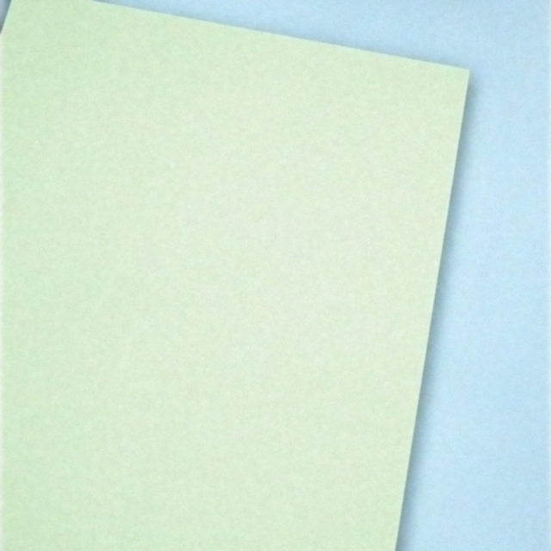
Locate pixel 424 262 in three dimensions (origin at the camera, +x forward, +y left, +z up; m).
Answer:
(0.711, -0.064, 0.006)

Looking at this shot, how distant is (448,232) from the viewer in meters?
0.727

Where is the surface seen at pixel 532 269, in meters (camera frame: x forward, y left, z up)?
(0.721, -0.112, 0.003)

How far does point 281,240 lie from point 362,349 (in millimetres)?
61

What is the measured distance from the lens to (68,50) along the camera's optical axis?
2.464ft

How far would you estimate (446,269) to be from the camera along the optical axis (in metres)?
0.719

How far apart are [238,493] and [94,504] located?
5.7 cm

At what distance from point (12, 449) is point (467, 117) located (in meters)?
0.257

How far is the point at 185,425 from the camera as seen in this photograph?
2.202 ft

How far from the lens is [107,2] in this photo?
2.538 feet

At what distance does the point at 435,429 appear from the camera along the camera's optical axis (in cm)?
68.5

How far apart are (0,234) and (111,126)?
0.234 feet

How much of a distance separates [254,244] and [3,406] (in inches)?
5.02

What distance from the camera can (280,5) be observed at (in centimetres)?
77.8

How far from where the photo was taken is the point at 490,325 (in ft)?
2.322

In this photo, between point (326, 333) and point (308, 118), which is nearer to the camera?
point (326, 333)

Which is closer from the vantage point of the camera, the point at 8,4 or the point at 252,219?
the point at 252,219

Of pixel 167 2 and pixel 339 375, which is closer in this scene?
pixel 339 375

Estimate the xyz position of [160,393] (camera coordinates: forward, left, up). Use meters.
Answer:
(0.677, 0.047, -0.048)

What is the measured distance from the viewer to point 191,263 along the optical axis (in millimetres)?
705

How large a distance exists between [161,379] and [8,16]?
194mm
